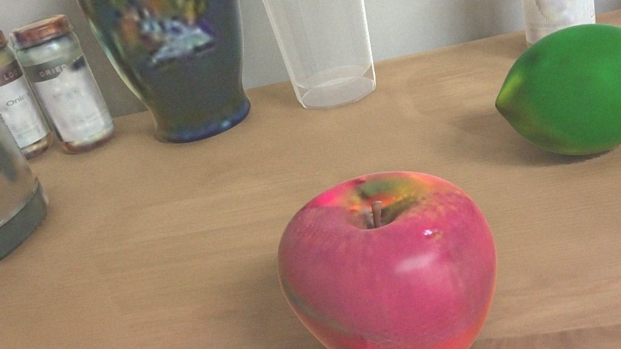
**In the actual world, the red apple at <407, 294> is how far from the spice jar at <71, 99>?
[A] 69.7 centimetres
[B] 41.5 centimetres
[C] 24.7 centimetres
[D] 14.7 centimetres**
[B]

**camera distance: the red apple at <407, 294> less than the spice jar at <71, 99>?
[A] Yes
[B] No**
[A]

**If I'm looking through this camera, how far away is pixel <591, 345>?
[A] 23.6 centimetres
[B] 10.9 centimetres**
[A]

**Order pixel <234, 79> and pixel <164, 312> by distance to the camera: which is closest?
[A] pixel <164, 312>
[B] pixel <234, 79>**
[A]

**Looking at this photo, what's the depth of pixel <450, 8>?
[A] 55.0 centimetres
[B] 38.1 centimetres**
[A]

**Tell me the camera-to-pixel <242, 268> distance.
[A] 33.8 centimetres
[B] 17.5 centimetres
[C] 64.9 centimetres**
[A]

